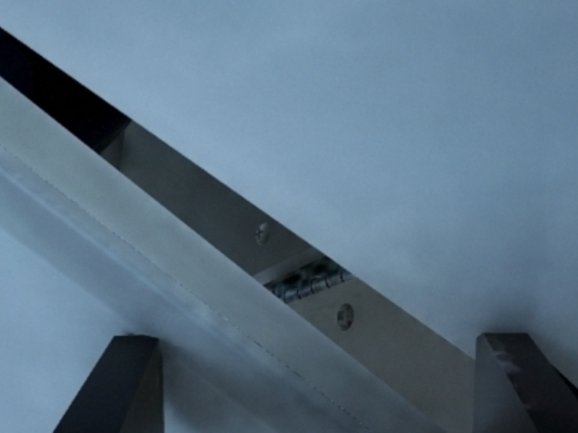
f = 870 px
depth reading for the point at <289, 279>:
30.1 cm
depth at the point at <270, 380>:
9.9 cm
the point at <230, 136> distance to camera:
9.1 cm
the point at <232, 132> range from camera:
9.1 cm
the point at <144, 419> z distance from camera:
9.2 cm
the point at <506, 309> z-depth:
10.2 cm
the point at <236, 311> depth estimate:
9.8 cm
